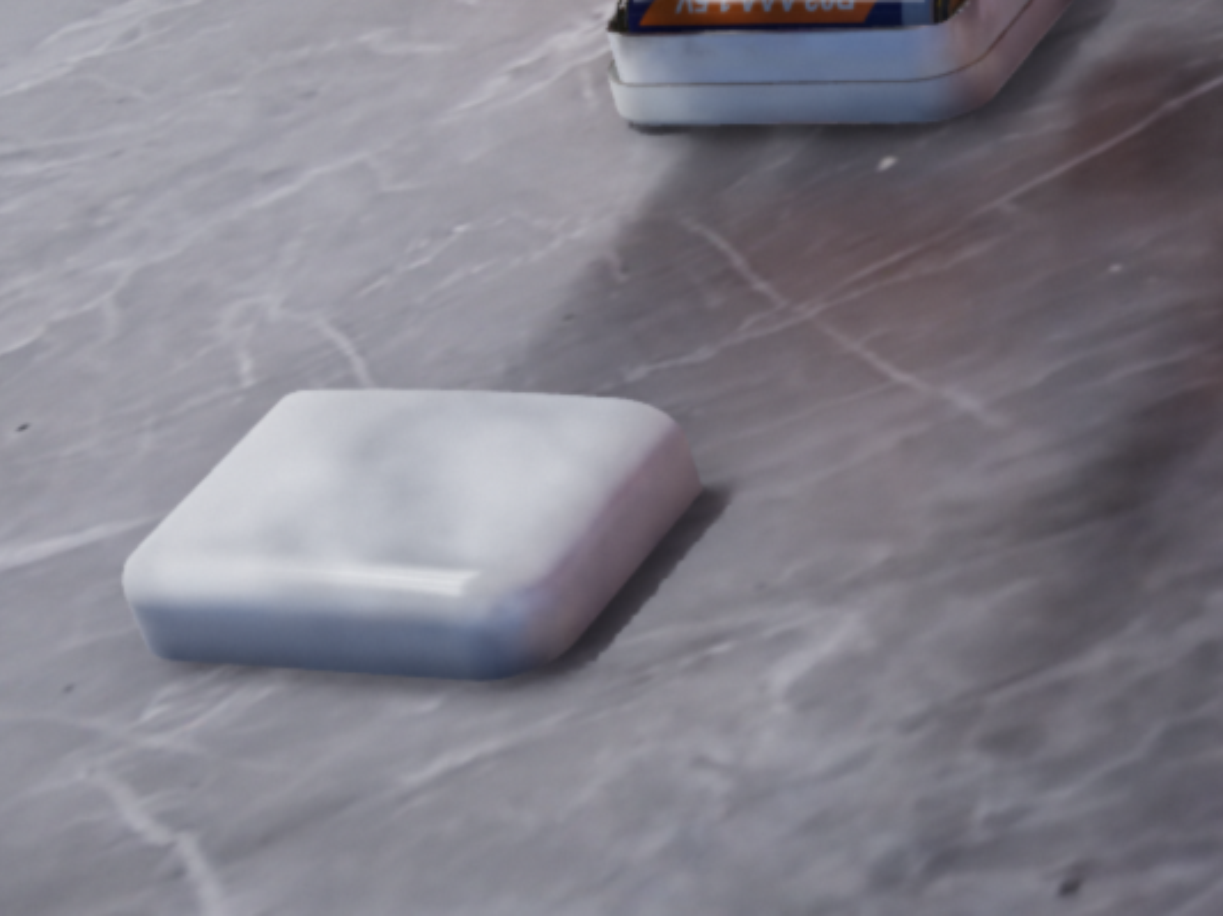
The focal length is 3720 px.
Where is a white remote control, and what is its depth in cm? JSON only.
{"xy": [877, 86], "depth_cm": 44.4}
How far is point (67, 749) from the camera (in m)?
0.369
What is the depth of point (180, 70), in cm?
52.7
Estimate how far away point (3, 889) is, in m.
0.350
